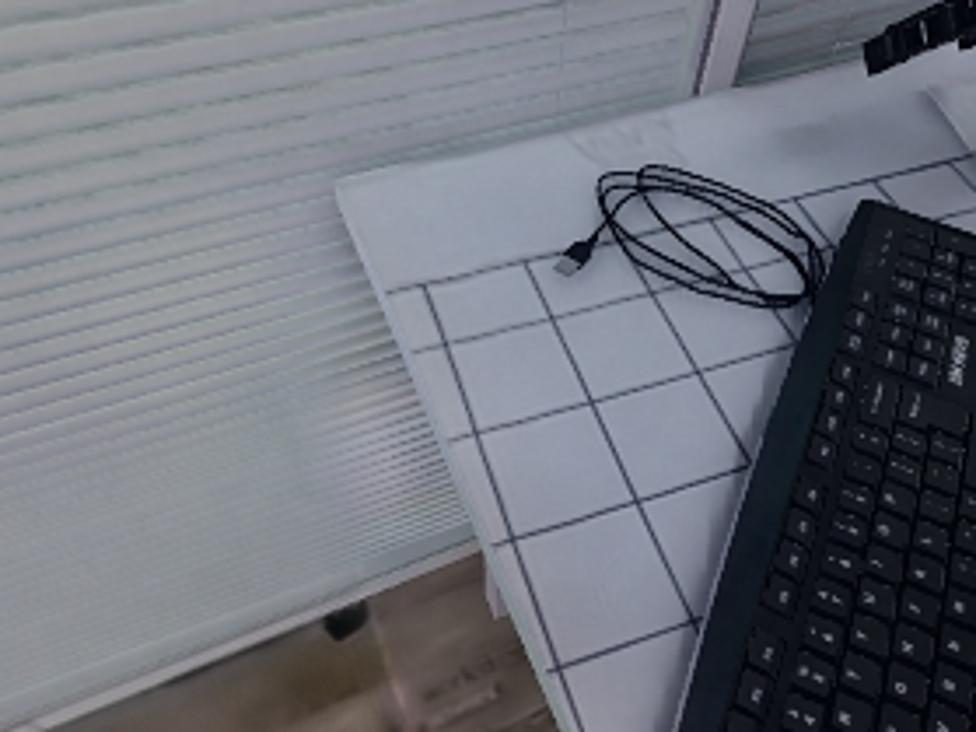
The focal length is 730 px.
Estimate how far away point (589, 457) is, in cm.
40.6
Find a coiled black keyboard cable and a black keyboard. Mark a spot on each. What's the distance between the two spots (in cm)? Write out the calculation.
Coiled black keyboard cable: pixel (582, 250), depth ≈ 48.6 cm
Black keyboard: pixel (855, 565), depth ≈ 34.9 cm
Gap in the image plane ≈ 21.5 cm
Depth gap = 48.6 - 34.9 = 13.7 cm
Distance = √(gap in the image plane² + depth gap²) = √(21.5² + 13.7²) = 25.5 cm
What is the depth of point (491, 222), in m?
0.512
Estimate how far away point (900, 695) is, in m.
0.317
